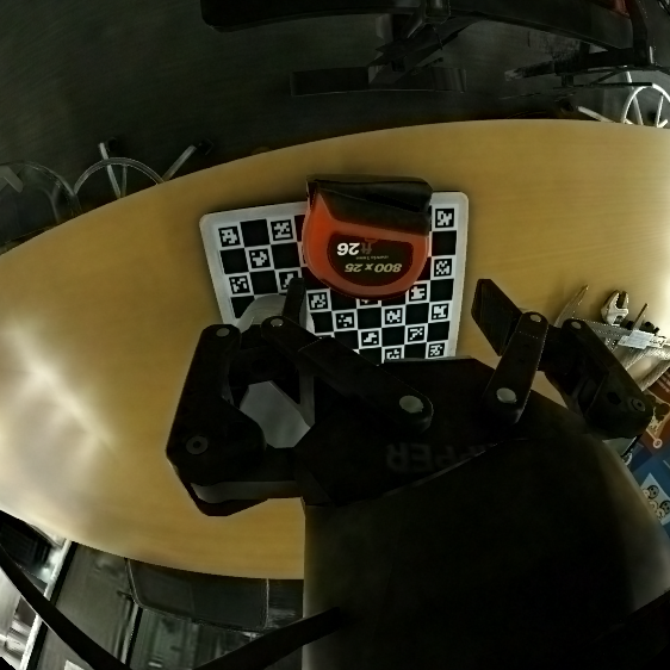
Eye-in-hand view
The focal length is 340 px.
[INFO] the chair seen at (20, 202) / the spot at (265, 261) distance: 64.8 centimetres
[INFO] the tape measure seen at (374, 254) depth estimate: 19.4 centimetres
[INFO] camera range to the silver calipers seen at (634, 329): 28.6 centimetres
[INFO] farther from camera (the spot at (320, 478) vs the chair seen at (20, 202)): the chair seen at (20, 202)
[INFO] direct distance the silver calipers seen at (634, 329)–the tape measure seen at (374, 254): 34.5 centimetres
[INFO] camera range to the spot at (17, 283): 24.9 centimetres
[INFO] dist the spot at (371, 193) to the spot at (17, 283): 37.8 centimetres
